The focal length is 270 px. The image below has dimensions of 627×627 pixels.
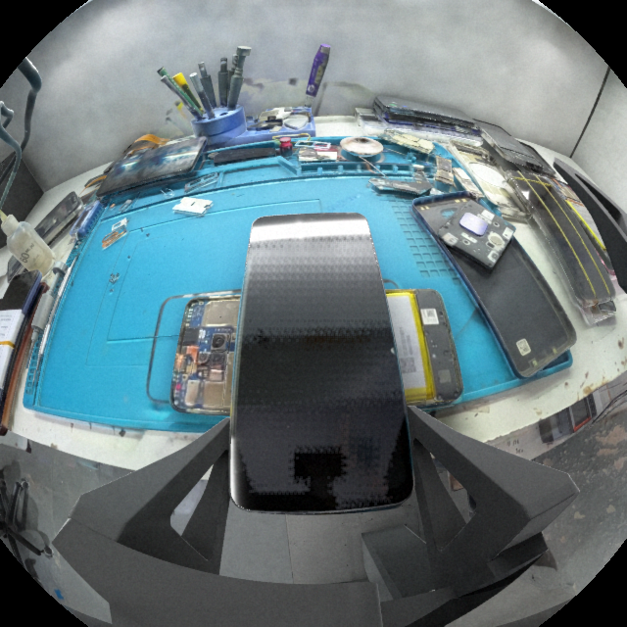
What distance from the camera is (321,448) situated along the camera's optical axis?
97 millimetres

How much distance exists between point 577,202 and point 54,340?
627mm

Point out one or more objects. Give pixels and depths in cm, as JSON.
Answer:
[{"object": "translucent bottle", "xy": [33, 257], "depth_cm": 17.3}, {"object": "black screen", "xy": [326, 429], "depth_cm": 10.1}]

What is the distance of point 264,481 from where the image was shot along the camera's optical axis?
3.53 inches

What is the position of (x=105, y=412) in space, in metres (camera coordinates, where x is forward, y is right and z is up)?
(0.133, -0.141, -0.068)

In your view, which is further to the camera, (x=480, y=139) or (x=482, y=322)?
(x=480, y=139)

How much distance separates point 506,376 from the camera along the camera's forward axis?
139mm

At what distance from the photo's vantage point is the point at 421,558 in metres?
0.302

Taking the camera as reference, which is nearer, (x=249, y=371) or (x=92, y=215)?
(x=249, y=371)

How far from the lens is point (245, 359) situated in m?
0.117

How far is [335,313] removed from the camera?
0.421ft

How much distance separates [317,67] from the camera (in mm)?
225

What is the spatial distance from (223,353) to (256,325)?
0.033 meters

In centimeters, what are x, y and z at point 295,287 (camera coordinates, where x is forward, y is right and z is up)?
(13.7, -0.9, 1.3)

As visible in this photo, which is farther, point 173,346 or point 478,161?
point 478,161

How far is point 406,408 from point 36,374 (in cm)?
29.0

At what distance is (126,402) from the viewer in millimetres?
137

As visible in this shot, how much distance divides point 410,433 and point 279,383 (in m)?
0.060
